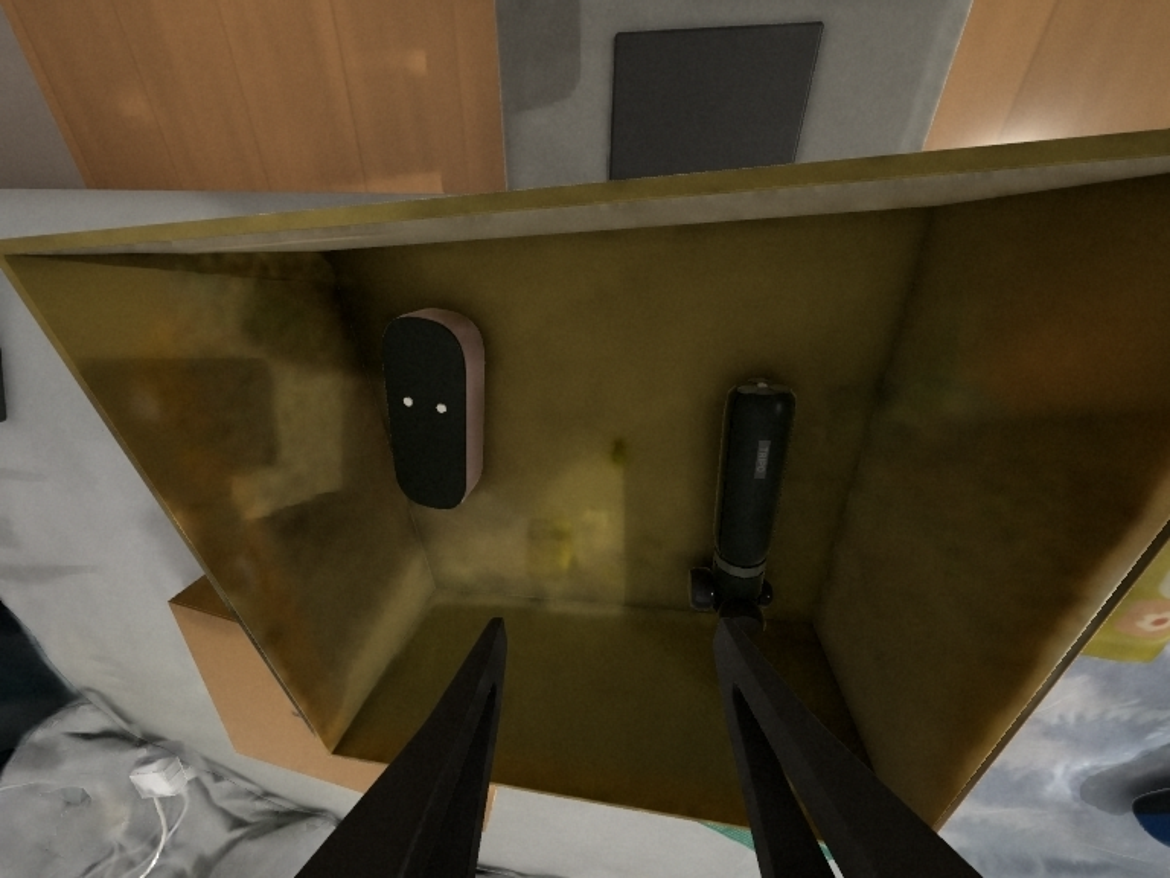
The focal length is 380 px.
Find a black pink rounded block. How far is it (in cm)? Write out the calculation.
Position in the image: (424, 412)
Endpoints: (433, 307), (433, 507)
Span in the image = 507 - 307 = 200 px
True span: about 11.2 cm
Depth = focal length * true span / span in the image = 380 * 11.2 / 200 = 21.3 cm
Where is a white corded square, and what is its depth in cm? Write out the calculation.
Position in the image: (165, 775)
Endpoints: (132, 781), (185, 774)
Span in the image = sqrt((185 - 132)^2 + (781 - 774)^2) = 53 px
True span: about 7.4 cm
Depth = focal length * true span / span in the image = 380 * 7.4 / 53 = 53.1 cm
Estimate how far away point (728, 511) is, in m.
0.196
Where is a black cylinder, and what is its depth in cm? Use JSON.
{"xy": [750, 528], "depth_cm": 19.3}
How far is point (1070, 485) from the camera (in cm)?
10.0
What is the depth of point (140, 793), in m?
0.560
